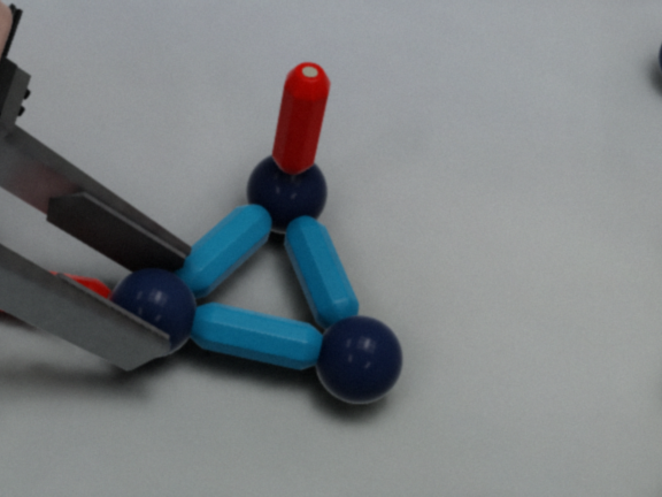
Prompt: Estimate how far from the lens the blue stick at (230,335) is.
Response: approx. 50.6cm

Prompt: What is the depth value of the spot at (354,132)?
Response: approx. 60.8cm

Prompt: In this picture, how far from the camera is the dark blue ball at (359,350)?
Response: approx. 50.3cm

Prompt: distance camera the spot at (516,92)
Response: approx. 64.3cm

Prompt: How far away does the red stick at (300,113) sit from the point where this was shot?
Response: approx. 51.3cm

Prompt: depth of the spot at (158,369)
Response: approx. 51.8cm

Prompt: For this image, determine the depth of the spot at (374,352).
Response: approx. 50.3cm

